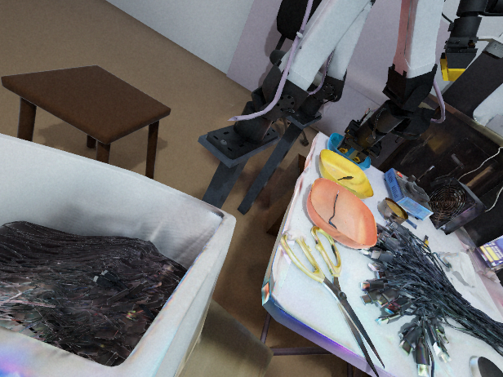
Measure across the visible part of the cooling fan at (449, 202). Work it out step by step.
Actual size ≈ 12.4 cm
Opposite edges: (438, 187), (465, 223)
Size in the image = √((465 − 438)² + (223 − 187)²) = 45 px
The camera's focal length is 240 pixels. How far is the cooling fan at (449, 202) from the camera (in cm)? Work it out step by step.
Depth = focal length × actual size ÷ size in the image = 240 × 12.4 ÷ 45 = 66.1 cm
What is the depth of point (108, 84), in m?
0.748
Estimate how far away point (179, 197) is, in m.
0.449
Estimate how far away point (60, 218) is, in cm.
47.2
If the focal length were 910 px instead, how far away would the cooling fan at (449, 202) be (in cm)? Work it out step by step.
Depth = focal length × actual size ÷ size in the image = 910 × 12.4 ÷ 45 = 250.8 cm
